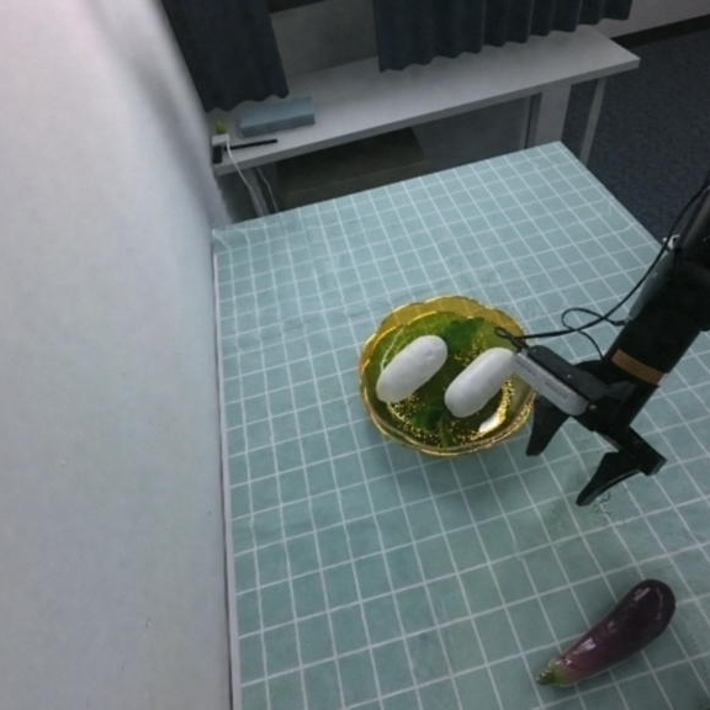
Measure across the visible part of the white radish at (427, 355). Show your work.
Real span ≈ 5.4 cm
Edges: (414, 340), (438, 368)
Apparent span = √((438 - 414)² + (368 - 340)²) = 37 px
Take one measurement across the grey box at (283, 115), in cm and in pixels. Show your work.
Real span ≈ 20.6 cm
Edges: (240, 124), (314, 109)
Apparent span = √((314 - 240)² + (124 - 109)²) = 76 px
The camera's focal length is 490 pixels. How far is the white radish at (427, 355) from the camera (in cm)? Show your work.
Distance from the camera = focal length · real span / apparent span = 490 · 5.4 / 37 = 71.5 cm
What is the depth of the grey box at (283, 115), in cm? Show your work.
Distance from the camera = focal length · real span / apparent span = 490 · 20.6 / 76 = 132.8 cm
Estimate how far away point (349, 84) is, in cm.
146.8
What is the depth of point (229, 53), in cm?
130.8
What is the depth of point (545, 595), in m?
0.547
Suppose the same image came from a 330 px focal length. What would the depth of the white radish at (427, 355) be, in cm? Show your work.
Distance from the camera = focal length · real span / apparent span = 330 · 5.4 / 37 = 48.2 cm
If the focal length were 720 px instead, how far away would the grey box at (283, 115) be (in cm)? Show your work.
Distance from the camera = focal length · real span / apparent span = 720 · 20.6 / 76 = 195.2 cm
